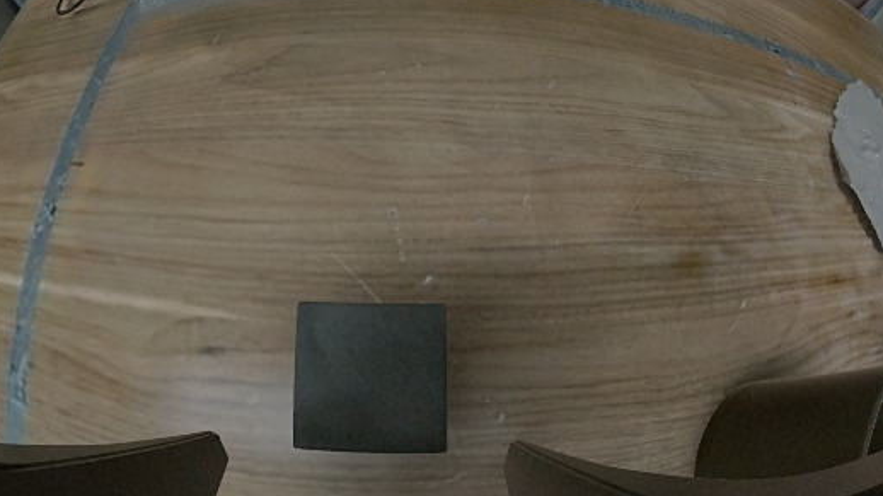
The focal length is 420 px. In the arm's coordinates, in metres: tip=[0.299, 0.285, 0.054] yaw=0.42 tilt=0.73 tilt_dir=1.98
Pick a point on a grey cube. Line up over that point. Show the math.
Grey cube: pixel (365, 380)
Where the gripper would land: (370, 435)
Gap right in the picture ≈ -0.002 m
Gap up in the picture ≈ 0.018 m
Picture right, in the arm's axes = (cos(yaw), sin(yaw)) = (cos(0.42), sin(0.42)) = (0.913, 0.408)
Picture up, in the arm's axes = (-sin(yaw), cos(yaw)) = (-0.408, 0.913)
Move = gap right · picture right + gap up · picture up = -0.002 · (0.913, 0.408) + 0.018 · (-0.408, 0.913) = (-0.009, 0.016) m
Goal = tip + move = (0.299, 0.285) + (-0.009, 0.016) = (0.290, 0.301) m
Length of the move = √((-0.009)² + 0.016²) = 0.018 m
Lined up before moving (within 0.02 m)? 0.018 < 0.02, so yes
